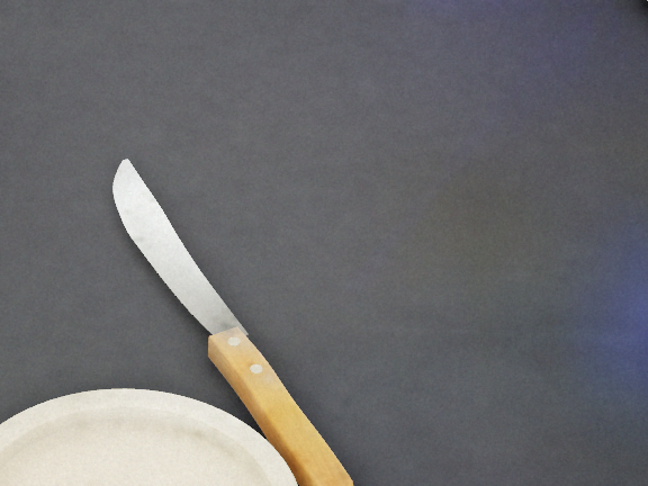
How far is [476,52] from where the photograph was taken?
1442 mm

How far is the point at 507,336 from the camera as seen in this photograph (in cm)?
131.2

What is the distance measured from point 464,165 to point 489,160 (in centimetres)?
1.2

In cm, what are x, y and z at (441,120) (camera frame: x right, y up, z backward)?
(4.9, 5.1, -140.7)

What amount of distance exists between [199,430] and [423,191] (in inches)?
6.93

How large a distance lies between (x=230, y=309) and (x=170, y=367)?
40mm

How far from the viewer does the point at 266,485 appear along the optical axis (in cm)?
122.8

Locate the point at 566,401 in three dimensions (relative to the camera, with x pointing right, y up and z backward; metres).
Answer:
(0.092, -0.060, -1.287)

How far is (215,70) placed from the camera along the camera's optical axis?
142.3cm

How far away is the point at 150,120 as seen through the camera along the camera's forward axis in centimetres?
139.7

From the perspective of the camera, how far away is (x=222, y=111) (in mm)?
1403

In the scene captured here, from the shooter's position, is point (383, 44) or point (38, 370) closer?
point (38, 370)

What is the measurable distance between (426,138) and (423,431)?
0.170 metres

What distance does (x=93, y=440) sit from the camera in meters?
1.246

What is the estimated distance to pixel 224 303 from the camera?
1.307 metres

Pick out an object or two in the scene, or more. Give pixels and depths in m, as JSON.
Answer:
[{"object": "knife", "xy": [278, 405], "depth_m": 1.257}]

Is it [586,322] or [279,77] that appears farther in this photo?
[279,77]
